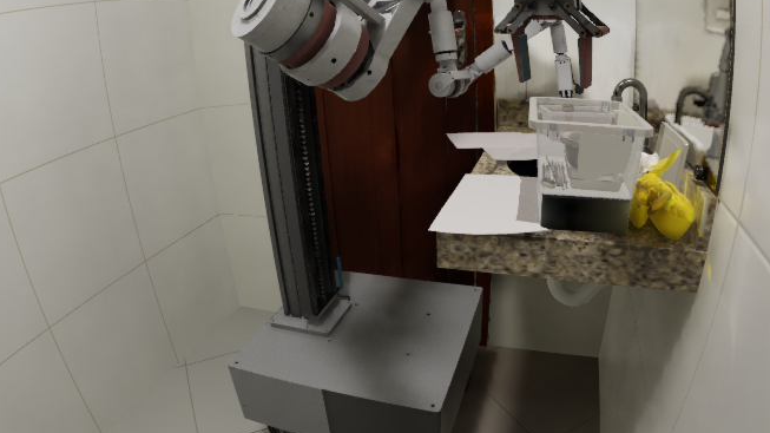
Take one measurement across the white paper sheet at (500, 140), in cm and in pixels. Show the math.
Physical span ≈ 22.3 cm
Edges: (450, 140), (531, 140)
Span in pixels = 531 - 450 = 81 px
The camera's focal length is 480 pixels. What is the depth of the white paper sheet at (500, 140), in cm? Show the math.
Depth = focal length · physical span / span in pixels = 480 · 22.3 / 81 = 132.1 cm
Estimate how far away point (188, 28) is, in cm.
164.4
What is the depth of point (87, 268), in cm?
135.2
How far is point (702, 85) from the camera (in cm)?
61.3
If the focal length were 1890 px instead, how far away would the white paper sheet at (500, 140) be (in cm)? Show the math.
Depth = focal length · physical span / span in pixels = 1890 · 22.3 / 81 = 520.3 cm
